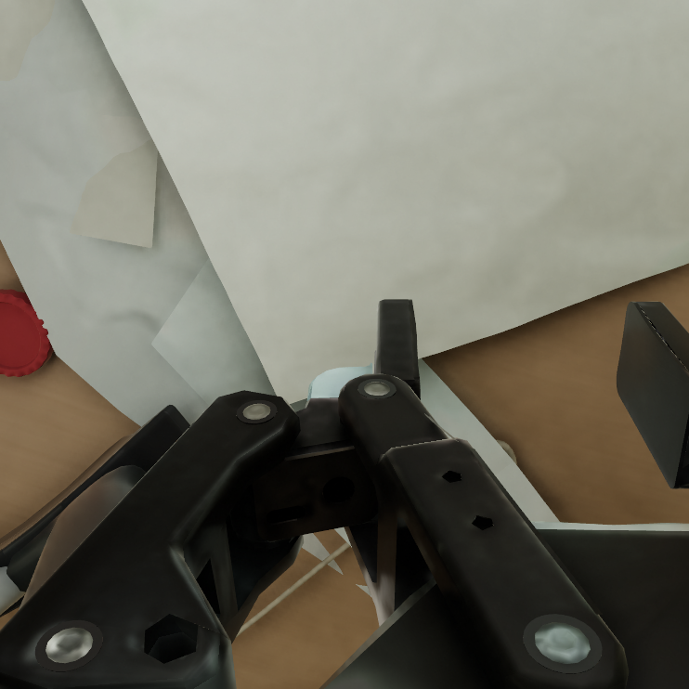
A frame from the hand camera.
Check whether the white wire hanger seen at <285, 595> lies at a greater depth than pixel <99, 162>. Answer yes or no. yes
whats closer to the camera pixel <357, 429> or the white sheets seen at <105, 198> pixel <357, 429>
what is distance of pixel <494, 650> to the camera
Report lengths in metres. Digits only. 0.073
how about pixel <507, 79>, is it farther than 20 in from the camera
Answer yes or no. no
